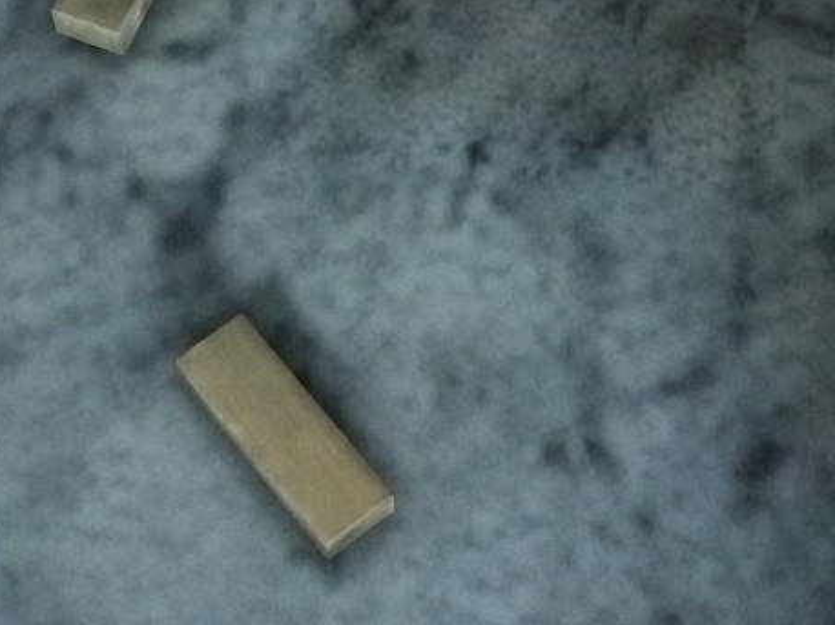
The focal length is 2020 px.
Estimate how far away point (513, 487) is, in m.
0.606
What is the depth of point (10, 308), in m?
0.641
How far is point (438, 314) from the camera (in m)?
0.630
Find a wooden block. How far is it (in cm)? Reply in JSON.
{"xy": [243, 398], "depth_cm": 60.7}
